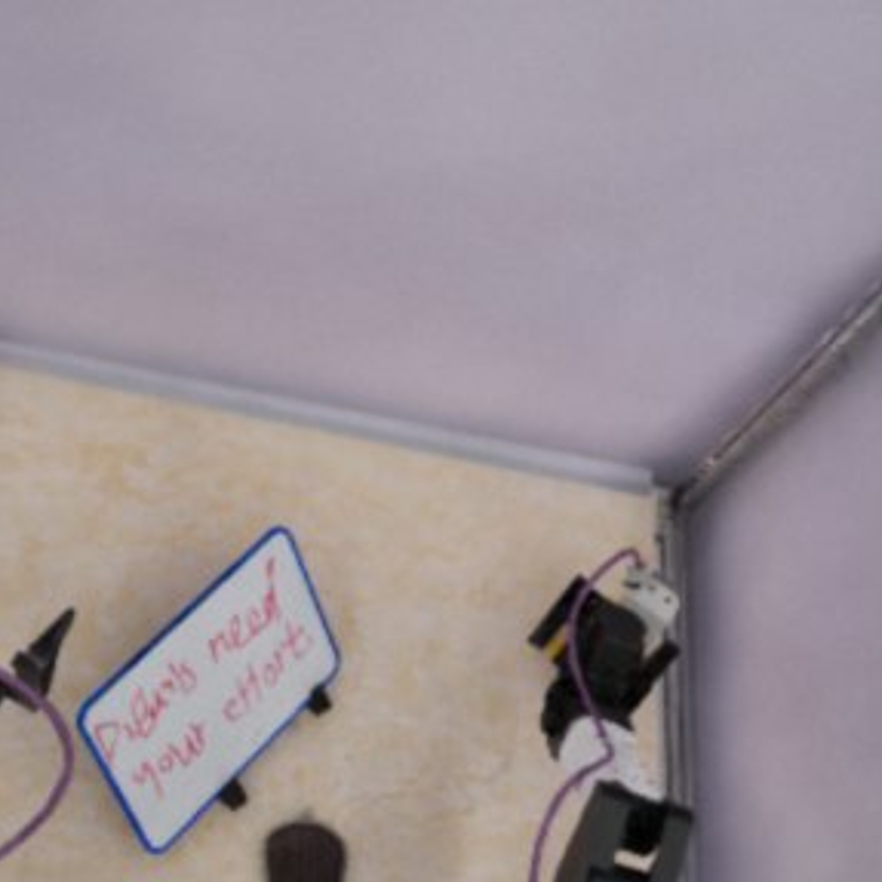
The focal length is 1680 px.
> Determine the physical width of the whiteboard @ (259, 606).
Roughly 0.30 meters
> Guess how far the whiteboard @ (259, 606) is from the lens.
Roughly 1.72 meters
